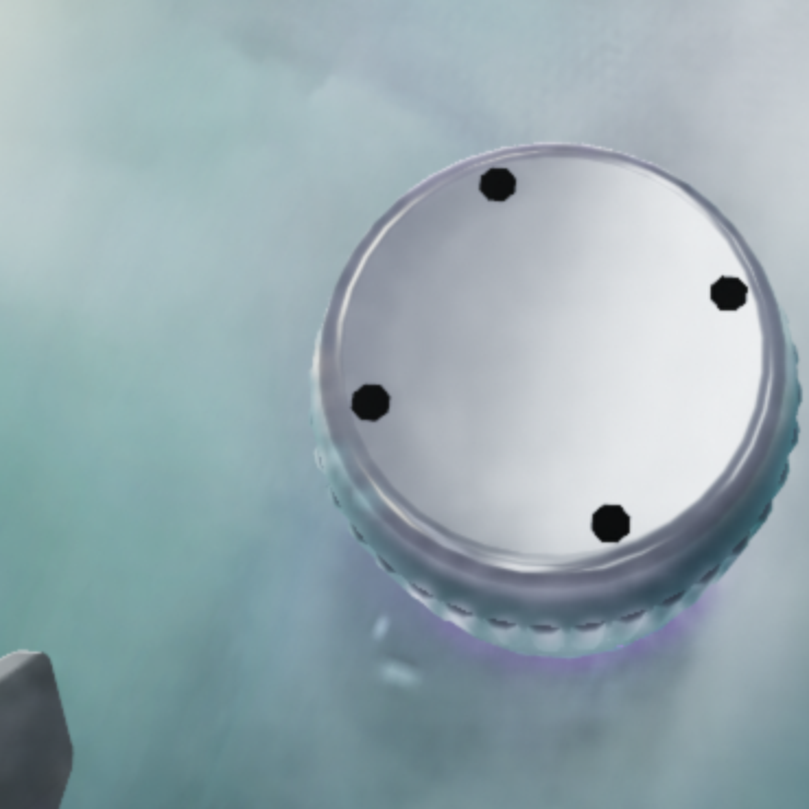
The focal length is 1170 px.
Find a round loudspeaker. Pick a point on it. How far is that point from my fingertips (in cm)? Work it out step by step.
Where the fingertips would meet: pixel (528, 711), depth ≈ 11.0 cm
Round loudspeaker: pixel (556, 333), depth ≈ 12.8 cm
Ahead = object depth − fingertip depth = 12.8 − 11.0 = 1.8 cm
Right of the fingertips ≈ 0.2 cm
Down from the fingertips ≈ -3.7 cm
Distance = √(ahead² + right² + down²) = √(1.8² + 0.2² + (-3.7)²) = 4.1 cm
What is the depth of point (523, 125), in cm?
20.6
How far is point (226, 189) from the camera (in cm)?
20.3
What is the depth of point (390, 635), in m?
0.184
